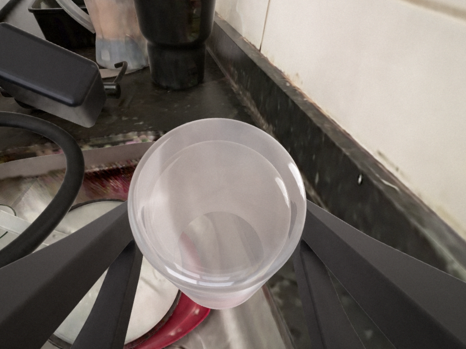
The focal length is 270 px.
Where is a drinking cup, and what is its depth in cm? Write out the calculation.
Position in the image: (226, 210)
Edges: (154, 143), (279, 268)
Size in the image = √((279 − 154)² + (268 − 143)²) = 177 px
Physical size ≈ 4.6 cm
Depth = focal length × physical size ÷ size in the image = 270 × 4.6 ÷ 177 = 7.0 cm
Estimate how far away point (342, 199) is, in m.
0.274
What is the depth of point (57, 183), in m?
0.407
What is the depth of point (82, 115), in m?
0.127
